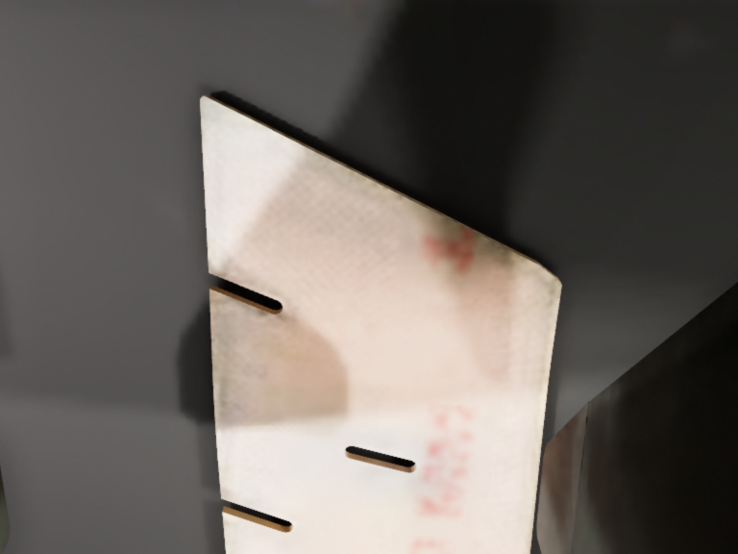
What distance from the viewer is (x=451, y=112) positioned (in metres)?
0.109

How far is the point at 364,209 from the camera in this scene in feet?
0.361

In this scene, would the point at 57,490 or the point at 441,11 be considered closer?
the point at 441,11

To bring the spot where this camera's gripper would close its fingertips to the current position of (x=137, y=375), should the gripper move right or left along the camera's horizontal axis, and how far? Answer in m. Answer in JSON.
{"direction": "left", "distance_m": 0.019}

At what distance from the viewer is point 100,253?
11.4 cm

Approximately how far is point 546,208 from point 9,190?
6.5 cm

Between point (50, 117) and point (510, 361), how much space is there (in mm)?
63

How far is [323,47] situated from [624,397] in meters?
0.054

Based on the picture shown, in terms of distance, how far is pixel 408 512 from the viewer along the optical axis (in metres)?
0.124

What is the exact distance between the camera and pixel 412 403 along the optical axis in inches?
4.68

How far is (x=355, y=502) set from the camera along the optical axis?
0.124 m

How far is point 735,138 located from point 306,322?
0.056 meters

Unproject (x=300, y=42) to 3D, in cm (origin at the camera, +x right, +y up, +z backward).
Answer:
(-0.8, 2.7, -10.6)

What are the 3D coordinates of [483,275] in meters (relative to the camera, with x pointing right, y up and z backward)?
(0.014, 0.000, -0.113)

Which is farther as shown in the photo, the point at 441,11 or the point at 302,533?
the point at 302,533

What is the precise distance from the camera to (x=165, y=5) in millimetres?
104

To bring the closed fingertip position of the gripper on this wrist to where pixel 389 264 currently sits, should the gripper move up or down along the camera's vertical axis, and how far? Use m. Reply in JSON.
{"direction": "up", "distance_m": 0.017}

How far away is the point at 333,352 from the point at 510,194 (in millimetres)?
29

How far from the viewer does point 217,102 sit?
10.6 centimetres

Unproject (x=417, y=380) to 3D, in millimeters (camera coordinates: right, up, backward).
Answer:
(6, -13, -118)

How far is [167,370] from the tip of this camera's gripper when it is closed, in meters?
0.026

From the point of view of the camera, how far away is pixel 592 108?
0.109 metres

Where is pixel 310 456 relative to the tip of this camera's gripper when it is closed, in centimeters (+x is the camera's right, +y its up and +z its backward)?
(0.3, -0.7, -2.2)

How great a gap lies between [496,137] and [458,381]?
31 millimetres
